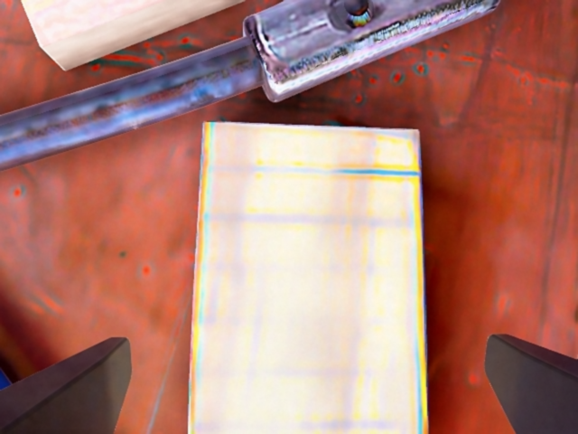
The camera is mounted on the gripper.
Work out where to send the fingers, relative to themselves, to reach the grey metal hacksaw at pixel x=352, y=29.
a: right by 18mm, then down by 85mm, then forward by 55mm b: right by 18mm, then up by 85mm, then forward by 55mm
b: right by 18mm, then up by 85mm, then forward by 55mm
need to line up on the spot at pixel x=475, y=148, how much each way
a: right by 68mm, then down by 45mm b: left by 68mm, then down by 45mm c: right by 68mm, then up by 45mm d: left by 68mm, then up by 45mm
c: right by 68mm, then up by 45mm
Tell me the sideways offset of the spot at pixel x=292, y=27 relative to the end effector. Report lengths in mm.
Left by 2mm
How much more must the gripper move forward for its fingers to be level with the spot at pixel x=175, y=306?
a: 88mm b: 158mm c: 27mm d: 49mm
d: 49mm
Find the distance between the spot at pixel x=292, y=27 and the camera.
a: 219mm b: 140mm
b: 140mm
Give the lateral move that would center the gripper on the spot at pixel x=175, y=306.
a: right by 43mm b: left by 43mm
b: left by 43mm
